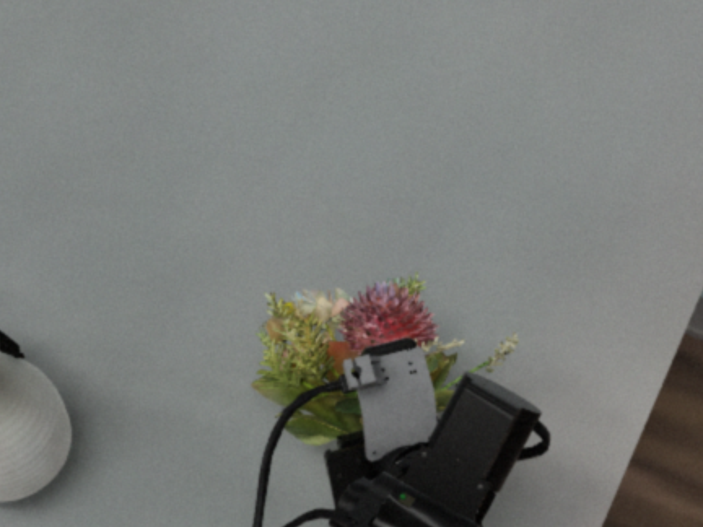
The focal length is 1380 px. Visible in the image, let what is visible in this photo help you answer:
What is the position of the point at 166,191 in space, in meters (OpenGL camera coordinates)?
(-0.170, 0.067, -1.280)

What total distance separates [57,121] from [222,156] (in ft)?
0.523

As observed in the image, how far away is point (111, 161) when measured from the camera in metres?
1.294

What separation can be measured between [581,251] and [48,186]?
493 mm

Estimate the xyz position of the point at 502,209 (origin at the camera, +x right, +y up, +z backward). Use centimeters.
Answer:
(14.0, 5.1, -127.8)

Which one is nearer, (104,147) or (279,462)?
(279,462)

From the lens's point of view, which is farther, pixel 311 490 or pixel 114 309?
pixel 114 309

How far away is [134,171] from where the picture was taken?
50.76 inches

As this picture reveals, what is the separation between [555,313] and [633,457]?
2.611ft

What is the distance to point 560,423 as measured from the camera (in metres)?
1.176

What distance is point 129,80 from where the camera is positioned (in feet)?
4.393

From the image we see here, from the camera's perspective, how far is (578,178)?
1296mm

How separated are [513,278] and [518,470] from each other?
0.183 metres

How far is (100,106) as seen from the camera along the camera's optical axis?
4.342 ft

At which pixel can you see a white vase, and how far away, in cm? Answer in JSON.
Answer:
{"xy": [20, 410], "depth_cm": 101.3}

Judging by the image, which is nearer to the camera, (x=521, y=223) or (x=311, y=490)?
(x=311, y=490)

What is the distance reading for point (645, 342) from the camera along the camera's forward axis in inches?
47.82

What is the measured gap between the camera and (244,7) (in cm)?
138.5
